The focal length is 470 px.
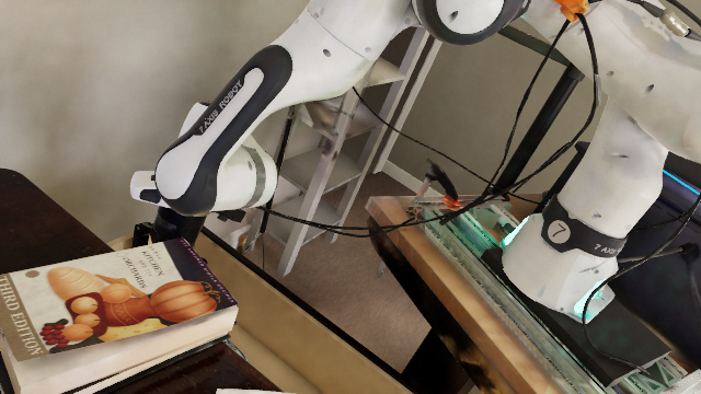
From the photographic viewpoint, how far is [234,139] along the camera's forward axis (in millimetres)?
580

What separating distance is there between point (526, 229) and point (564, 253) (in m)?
0.09

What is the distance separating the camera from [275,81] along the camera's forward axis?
55.5 cm

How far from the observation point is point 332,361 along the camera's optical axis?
0.84 m

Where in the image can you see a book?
[95, 297]

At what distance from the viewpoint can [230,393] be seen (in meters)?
0.49

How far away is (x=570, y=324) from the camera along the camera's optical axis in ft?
2.30

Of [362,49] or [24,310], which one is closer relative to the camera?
[24,310]

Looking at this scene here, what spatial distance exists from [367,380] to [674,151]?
0.57m

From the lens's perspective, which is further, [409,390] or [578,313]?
[409,390]

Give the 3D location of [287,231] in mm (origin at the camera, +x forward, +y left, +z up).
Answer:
(1847, 246, -135)

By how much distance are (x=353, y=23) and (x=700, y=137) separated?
40.7 centimetres

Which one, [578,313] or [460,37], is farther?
[578,313]

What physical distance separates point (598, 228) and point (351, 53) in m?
0.42

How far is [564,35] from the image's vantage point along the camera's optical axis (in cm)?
55.7

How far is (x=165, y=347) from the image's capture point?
0.47 m

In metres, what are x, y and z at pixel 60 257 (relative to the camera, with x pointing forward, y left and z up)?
(0.556, 0.341, -0.072)

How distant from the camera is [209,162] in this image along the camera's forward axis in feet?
1.92
